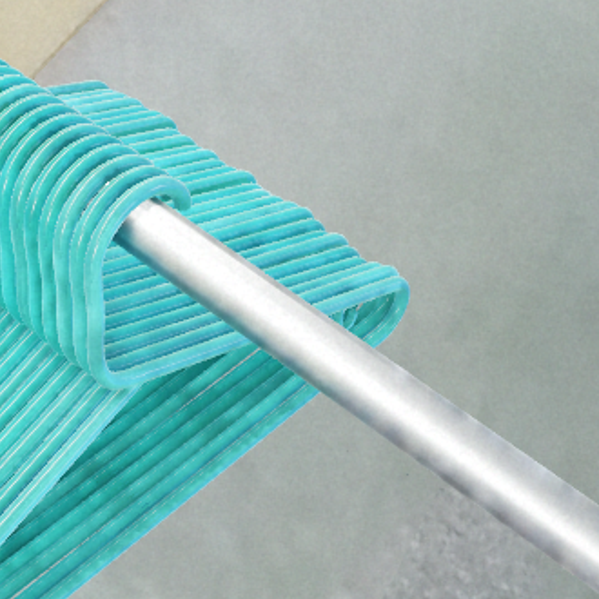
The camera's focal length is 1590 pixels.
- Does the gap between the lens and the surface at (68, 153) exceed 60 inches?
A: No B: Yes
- A: No
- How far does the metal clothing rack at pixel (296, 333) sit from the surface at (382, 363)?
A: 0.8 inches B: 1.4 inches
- B: 1.4 inches
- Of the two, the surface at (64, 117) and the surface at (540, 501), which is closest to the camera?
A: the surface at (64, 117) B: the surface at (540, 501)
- B: the surface at (540, 501)
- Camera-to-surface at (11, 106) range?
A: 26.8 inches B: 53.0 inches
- A: 26.8 inches
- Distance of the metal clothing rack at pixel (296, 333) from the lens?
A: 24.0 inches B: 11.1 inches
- A: 24.0 inches
